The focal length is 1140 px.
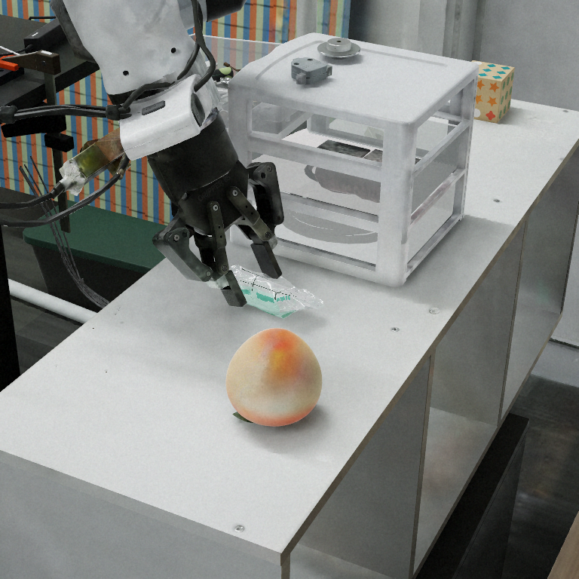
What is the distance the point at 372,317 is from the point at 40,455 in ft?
1.115

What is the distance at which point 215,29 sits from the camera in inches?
89.23

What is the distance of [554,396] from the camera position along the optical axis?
7.524ft

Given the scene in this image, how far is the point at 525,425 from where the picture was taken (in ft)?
4.748

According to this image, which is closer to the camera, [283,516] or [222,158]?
[283,516]

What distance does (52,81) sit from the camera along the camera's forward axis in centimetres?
151.3

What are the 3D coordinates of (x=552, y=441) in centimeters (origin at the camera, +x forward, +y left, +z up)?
(217.2, -50.1, -28.9)

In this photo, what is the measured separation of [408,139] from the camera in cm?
103.2

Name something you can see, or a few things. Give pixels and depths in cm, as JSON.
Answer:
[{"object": "peach", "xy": [275, 381], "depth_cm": 88.1}, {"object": "metal pulley", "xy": [332, 50], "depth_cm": 115.8}, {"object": "grey serial plug", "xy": [311, 72], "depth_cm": 109.4}]

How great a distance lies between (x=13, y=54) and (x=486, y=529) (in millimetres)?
883

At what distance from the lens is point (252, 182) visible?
41.75 inches

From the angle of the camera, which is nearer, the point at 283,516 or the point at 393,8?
the point at 283,516

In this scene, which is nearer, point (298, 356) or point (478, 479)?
point (298, 356)

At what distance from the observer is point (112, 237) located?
2467 mm

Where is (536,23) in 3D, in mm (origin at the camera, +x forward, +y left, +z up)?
(2161, -467, 503)

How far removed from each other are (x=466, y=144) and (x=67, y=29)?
433mm

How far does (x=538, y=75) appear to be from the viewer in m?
2.207

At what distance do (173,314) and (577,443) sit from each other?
1310 millimetres
